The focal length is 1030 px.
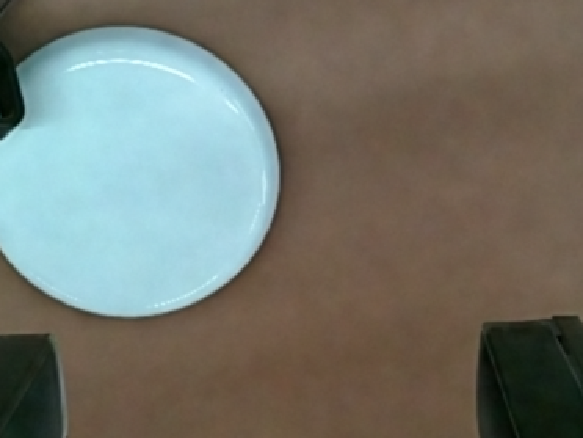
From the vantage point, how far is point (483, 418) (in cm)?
15.2

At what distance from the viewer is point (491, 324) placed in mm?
164

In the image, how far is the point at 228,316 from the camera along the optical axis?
2.169 feet

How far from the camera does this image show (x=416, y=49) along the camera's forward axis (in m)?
0.600

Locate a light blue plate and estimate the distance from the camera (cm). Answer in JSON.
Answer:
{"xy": [79, 189], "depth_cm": 60.3}

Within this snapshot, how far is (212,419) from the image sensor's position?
2.259ft

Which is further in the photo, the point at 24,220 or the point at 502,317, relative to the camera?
the point at 502,317

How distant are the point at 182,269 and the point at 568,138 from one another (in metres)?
0.247

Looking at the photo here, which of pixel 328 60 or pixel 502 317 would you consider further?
pixel 502 317

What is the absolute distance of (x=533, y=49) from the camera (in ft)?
1.975

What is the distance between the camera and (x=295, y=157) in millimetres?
623

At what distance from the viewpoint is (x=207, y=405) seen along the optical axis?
2.246ft

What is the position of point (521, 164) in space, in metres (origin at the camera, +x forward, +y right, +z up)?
(0.628, 0.141, 0.034)

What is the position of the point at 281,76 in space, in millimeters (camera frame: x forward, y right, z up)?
(604, -6, 85)

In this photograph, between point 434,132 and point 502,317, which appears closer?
point 434,132

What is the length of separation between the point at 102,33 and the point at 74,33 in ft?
0.060

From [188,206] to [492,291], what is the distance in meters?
0.203

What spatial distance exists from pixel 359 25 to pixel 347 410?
0.841 ft
